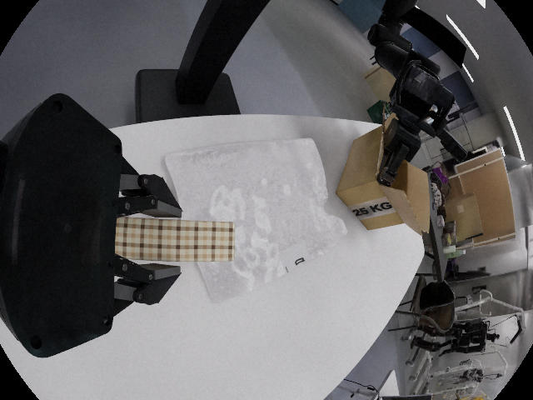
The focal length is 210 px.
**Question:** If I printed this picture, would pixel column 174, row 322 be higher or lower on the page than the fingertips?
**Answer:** Lower

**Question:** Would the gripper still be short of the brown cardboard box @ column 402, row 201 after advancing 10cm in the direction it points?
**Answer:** Yes

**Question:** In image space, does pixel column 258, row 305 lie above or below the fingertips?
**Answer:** Below

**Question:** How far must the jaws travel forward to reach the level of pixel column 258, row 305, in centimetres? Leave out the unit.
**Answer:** 15

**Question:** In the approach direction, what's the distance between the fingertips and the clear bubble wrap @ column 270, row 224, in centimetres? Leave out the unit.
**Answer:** 15

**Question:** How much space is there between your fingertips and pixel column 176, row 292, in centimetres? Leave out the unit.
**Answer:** 11

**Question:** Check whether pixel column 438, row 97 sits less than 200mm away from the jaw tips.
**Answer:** No

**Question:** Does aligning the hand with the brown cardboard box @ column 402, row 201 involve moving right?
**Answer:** Yes

